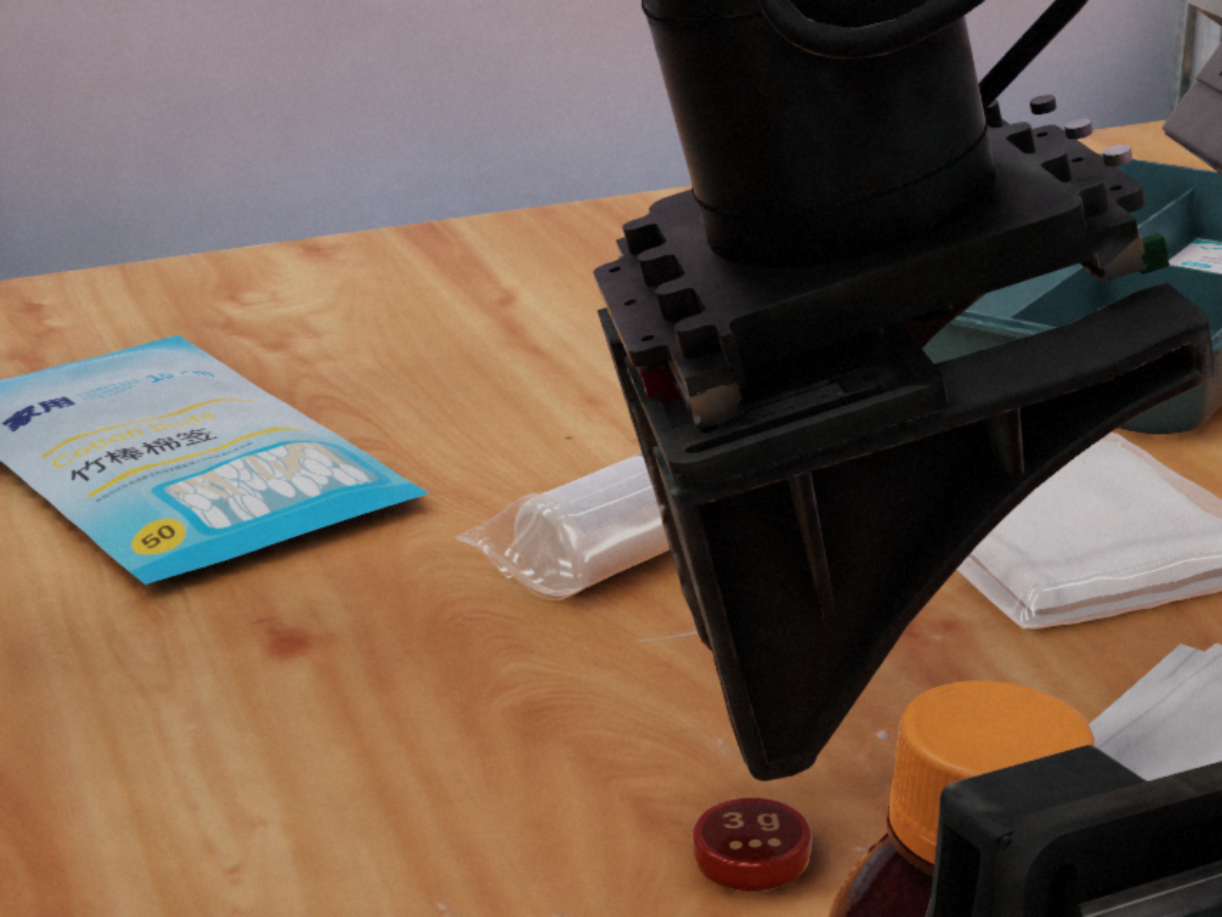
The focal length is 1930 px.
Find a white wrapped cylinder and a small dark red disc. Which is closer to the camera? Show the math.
White wrapped cylinder: at (585, 525), depth ≈ 53.3 cm
Small dark red disc: at (757, 861), depth ≈ 41.7 cm
Comparison: 41.7 < 53.3
Closer: small dark red disc
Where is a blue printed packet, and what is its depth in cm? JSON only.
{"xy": [181, 490], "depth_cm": 58.3}
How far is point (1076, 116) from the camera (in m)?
1.071
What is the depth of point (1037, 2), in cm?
103.2
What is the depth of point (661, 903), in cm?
41.7
